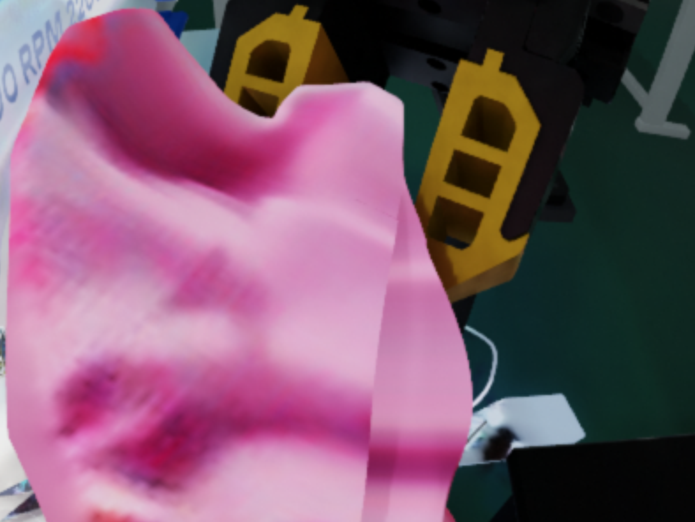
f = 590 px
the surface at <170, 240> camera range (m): 0.068
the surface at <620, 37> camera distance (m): 0.135
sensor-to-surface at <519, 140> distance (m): 0.118
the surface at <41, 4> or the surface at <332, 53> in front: surface at <332, 53>
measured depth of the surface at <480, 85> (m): 0.119
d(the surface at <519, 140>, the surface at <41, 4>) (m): 0.208
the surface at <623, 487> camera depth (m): 0.583
